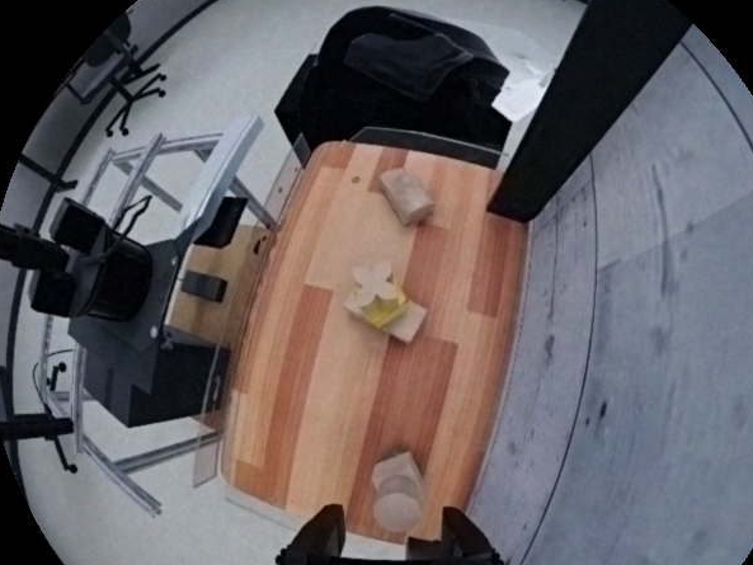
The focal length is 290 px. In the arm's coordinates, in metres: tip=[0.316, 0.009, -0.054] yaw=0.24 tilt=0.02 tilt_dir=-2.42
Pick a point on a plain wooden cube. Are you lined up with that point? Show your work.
Plain wooden cube: pixel (393, 467)
Where the gripper would land: (393, 511)
Offset right in the picture ≈ -0.002 m
Offset up in the picture ≈ 0.015 m
Picture right, in the arm's axes = (cos(yaw), sin(yaw)) = (cos(0.24), sin(0.24)) = (0.971, 0.238)
Picture up, in the arm's axes = (-sin(yaw), cos(yaw)) = (-0.238, 0.971)
Move = offset right × picture right + offset up × picture up = -0.002 × (0.971, 0.238) + 0.015 × (-0.238, 0.971) = (-0.006, 0.014) m
Target = tip + move = (0.316, 0.009) + (-0.006, 0.014) = (0.310, 0.023) m
Length of the move = √((-0.006)² + 0.014²) = 0.015 m
Lined up (within 0.02 m)? 0.015 < 0.02, so yes
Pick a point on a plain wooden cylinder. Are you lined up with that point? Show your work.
Plain wooden cylinder: pixel (401, 499)
Where the gripper would land: (393, 511)
Offset right in the picture ≈ 0.005 m
Offset up in the picture ≈ 0.008 m
Picture right, in the arm's axes = (cos(yaw), sin(yaw)) = (cos(0.24), sin(0.24)) = (0.971, 0.238)
Picture up, in the arm's axes = (-sin(yaw), cos(yaw)) = (-0.238, 0.971)
Move = offset right × picture right + offset up × picture up = 0.005 × (0.971, 0.238) + 0.008 × (-0.238, 0.971) = (0.003, 0.009) m
Target = tip + move = (0.316, 0.009) + (0.003, 0.009) = (0.319, 0.018) m
Length of the move = √(0.003² + 0.009²) = 0.009 m
Lined up (within 0.02 m)? 0.009 < 0.02, so yes
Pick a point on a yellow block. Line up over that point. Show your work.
Yellow block: pixel (387, 314)
Where the gripper would land: (393, 511)
Offset right in the picture ≈ -0.005 m
Offset up in the picture ≈ 0.122 m
Picture right, in the arm's axes = (cos(yaw), sin(yaw)) = (cos(0.24), sin(0.24)) = (0.971, 0.238)
Picture up, in the arm's axes = (-sin(yaw), cos(yaw)) = (-0.238, 0.971)
Move = offset right × picture right + offset up × picture up = -0.005 × (0.971, 0.238) + 0.122 × (-0.238, 0.971) = (-0.034, 0.117) m
Target = tip + move = (0.316, 0.009) + (-0.034, 0.117) = (0.282, 0.126) m
Length of the move = √((-0.034)² + 0.117²) = 0.122 m
Already lined up (within 0.02 m)? 0.122 ≥ 0.02, so no
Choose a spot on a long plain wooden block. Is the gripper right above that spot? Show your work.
Long plain wooden block: pixel (399, 326)
Where the gripper would land: (393, 511)
Offset right in the picture ≈ 0.002 m
Offset up in the picture ≈ 0.117 m
Picture right, in the arm's axes = (cos(yaw), sin(yaw)) = (cos(0.24), sin(0.24)) = (0.971, 0.238)
Picture up, in the arm's axes = (-sin(yaw), cos(yaw)) = (-0.238, 0.971)
Move = offset right × picture right + offset up × picture up = 0.002 × (0.971, 0.238) + 0.117 × (-0.238, 0.971) = (-0.026, 0.114) m
Target = tip + move = (0.316, 0.009) + (-0.026, 0.114) = (0.290, 0.123) m
Length of the move = √((-0.026)² + 0.114²) = 0.117 m
Lined up (within 0.02 m)? 0.117 ≥ 0.02, so no
